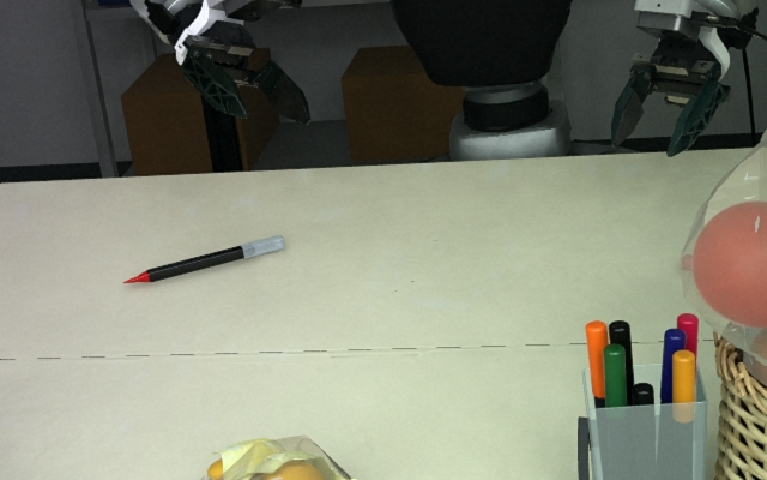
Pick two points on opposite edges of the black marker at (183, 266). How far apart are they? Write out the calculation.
Real span ≈ 10.8 cm
Edge pixels: (123, 282), (243, 251)
Span in pixels = √((243 - 123)² + (282 - 251)²) = 124 px
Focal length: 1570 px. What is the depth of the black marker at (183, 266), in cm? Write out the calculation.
Depth = focal length × real span / span in pixels = 1570 × 10.8 / 124 = 136.7 cm
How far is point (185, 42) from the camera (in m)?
1.362
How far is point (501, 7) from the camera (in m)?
1.609
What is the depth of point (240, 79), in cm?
143.7
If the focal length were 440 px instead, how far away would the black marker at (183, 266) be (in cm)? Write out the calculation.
Depth = focal length × real span / span in pixels = 440 × 10.8 / 124 = 38.3 cm
